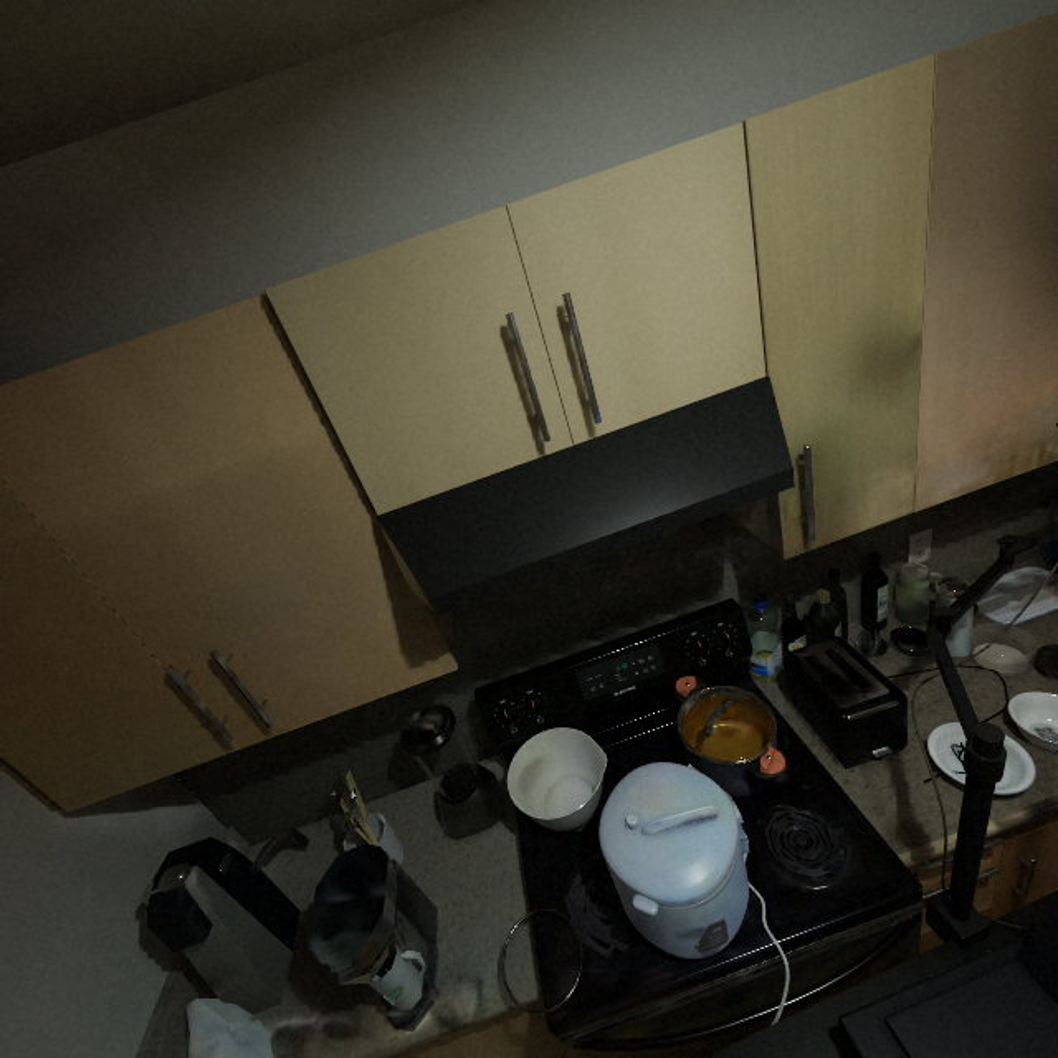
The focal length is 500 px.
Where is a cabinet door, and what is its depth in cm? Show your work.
Position in the image: (842, 379)
Opposite edges: (837, 87), (874, 527)
Span in pixels = √((874 - 837)² + (527 - 87)²) = 442 px
Actual span ≈ 76.2 cm
Distance = focal length × actual span / span in pixels = 500 × 76.2 / 442 = 86.2 cm
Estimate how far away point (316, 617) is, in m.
0.963
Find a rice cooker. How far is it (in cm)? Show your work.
Position in the image: (688, 913)
Opposite edges: (615, 885), (745, 833)
Span in pixels = √((745 - 615)² + (885 - 833)²) = 140 px
Actual span ≈ 26.3 cm
Distance = focal length × actual span / span in pixels = 500 × 26.3 / 140 = 93.9 cm
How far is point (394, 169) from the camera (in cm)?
93.7
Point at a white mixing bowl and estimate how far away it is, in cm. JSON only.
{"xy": [567, 769], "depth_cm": 136.3}
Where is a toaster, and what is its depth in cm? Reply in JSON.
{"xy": [870, 713], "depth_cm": 114.3}
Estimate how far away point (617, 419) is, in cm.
86.6
